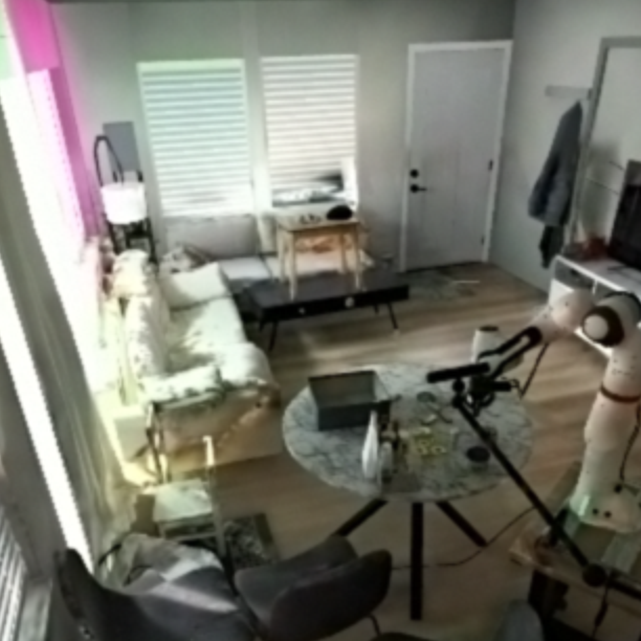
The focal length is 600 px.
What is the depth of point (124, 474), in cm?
304.1
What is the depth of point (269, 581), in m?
2.195
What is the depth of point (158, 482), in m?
2.974
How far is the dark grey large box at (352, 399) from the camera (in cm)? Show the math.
True size: about 34.4 cm
Edge pixels: (310, 404), (389, 395)
Size in pixels = sqrt((389 - 310)^2 + (404 - 395)^2) = 80 px
Depth = focal length * true size / size in pixels = 600 * 34.4 / 80 = 258.0 cm
